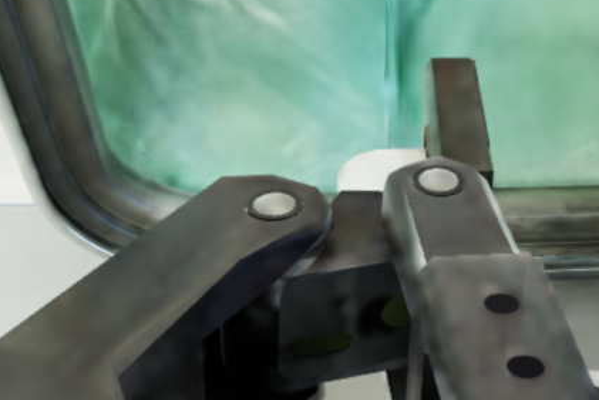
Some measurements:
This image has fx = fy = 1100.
The gripper's remaining advance to be level with pixel 245,70 is 3.4 inches.
The arm's lateral step to align the jaws with pixel 245,70 is 2.3 inches left.
